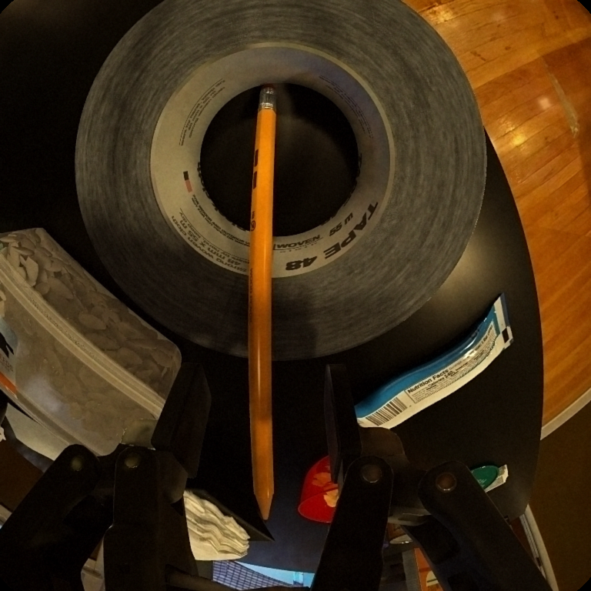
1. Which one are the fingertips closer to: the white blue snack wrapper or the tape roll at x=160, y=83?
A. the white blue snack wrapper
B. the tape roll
B. the tape roll
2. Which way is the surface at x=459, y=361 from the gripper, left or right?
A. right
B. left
A. right
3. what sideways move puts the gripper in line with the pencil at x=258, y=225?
Left: 1 mm
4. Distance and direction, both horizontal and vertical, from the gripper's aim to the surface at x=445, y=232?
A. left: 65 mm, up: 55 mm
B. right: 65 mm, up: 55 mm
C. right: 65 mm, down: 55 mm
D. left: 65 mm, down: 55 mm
B. right: 65 mm, up: 55 mm
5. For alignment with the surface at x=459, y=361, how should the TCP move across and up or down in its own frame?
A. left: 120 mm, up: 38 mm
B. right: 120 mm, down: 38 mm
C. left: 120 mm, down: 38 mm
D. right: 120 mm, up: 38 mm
B. right: 120 mm, down: 38 mm
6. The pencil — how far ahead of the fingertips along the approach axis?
18 mm
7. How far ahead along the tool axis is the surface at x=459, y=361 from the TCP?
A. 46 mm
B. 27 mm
A. 46 mm
